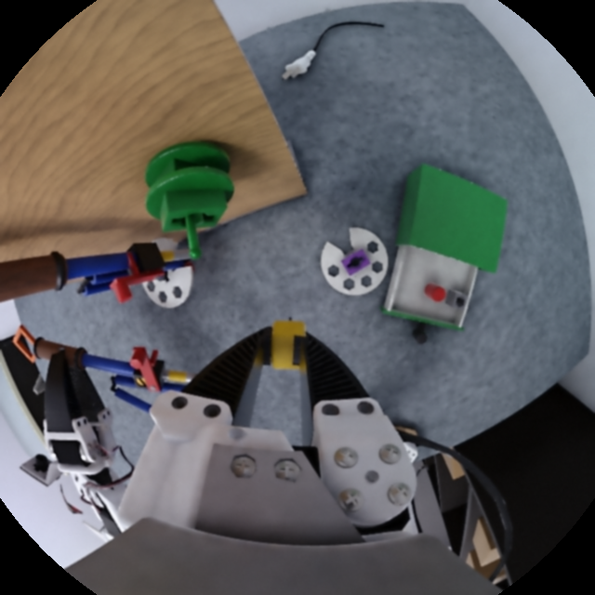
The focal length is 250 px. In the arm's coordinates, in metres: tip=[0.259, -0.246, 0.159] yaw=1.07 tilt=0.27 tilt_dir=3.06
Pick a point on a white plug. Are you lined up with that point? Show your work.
White plug: pixel (291, 70)
Where the gripper would land: (316, 291)
Offset right in the image ≈ -0.039 m
Offset up in the image ≈ 0.240 m
Image right, in the arm's axes = (cos(yaw), sin(yaw)) = (cos(1.07), sin(1.07)) = (0.480, 0.877)
Image up, in the arm's axes = (-sin(yaw), cos(yaw)) = (-0.877, 0.480)
Move = offset right · image right + offset up · image up = -0.039 · (0.480, 0.877) + 0.240 · (-0.877, 0.480) = (-0.229, 0.081) m
Target = tip + move = (0.259, -0.246) + (-0.229, 0.081) = (0.030, -0.165) m
Length of the move = √((-0.229)² + 0.081²) = 0.243 m
Lined up (within 0.02 m)? 0.243 ≥ 0.02, so no
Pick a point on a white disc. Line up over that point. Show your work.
White disc: pixel (330, 250)
Where the gripper would land: (316, 291)
Offset right in the image ≈ 0.011 m
Offset up in the image ≈ 0.041 m
Image right, in the arm's axes = (cos(yaw), sin(yaw)) = (cos(1.07), sin(1.07)) = (0.480, 0.877)
Image up, in the arm's axes = (-sin(yaw), cos(yaw)) = (-0.877, 0.480)
Move = offset right · image right + offset up · image up = 0.011 · (0.480, 0.877) + 0.041 · (-0.877, 0.480) = (-0.031, 0.029) m
Target = tip + move = (0.259, -0.246) + (-0.031, 0.029) = (0.228, -0.217) m
Length of the move = √((-0.031)² + 0.029²) = 0.042 m
Already lined up (within 0.02 m)? 0.042 ≥ 0.02, so no
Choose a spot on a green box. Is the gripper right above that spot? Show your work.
Green box: pixel (459, 237)
Where the gripper would land: (316, 291)
Offset right in the image ≈ 0.118 m
Offset up in the image ≈ 0.066 m
Image right, in the arm's axes = (cos(yaw), sin(yaw)) = (cos(1.07), sin(1.07)) = (0.480, 0.877)
Image up, in the arm's axes = (-sin(yaw), cos(yaw)) = (-0.877, 0.480)
Move = offset right · image right + offset up · image up = 0.118 · (0.480, 0.877) + 0.066 · (-0.877, 0.480) = (-0.001, 0.135) m
Target = tip + move = (0.259, -0.246) + (-0.001, 0.135) = (0.258, -0.111) m
Length of the move = √((-0.001)² + 0.135²) = 0.135 m
Lined up (within 0.02 m)? 0.135 ≥ 0.02, so no
